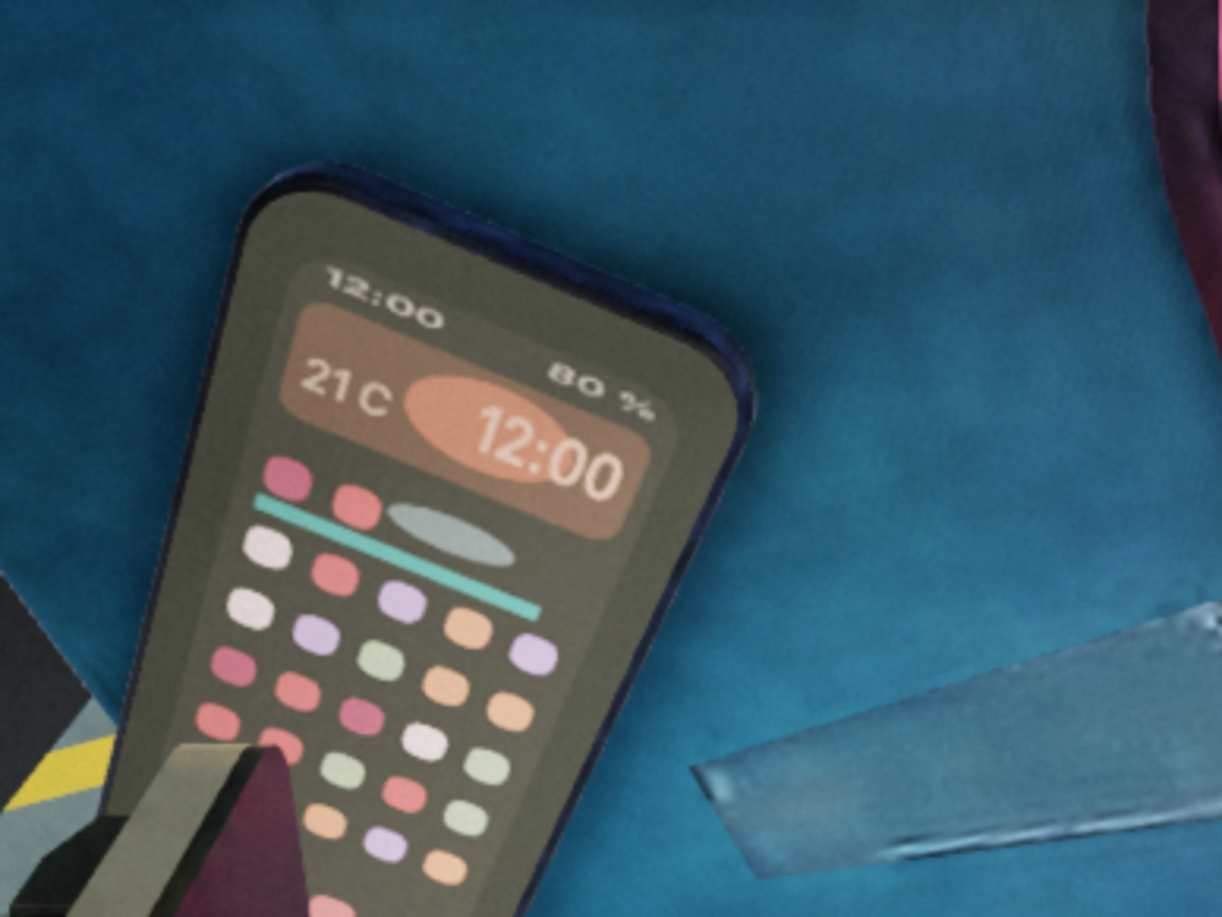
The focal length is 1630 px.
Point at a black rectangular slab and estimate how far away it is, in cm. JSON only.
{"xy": [451, 411], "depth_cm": 25.7}
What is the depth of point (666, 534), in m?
0.26
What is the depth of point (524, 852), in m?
0.30
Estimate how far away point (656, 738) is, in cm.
29.9
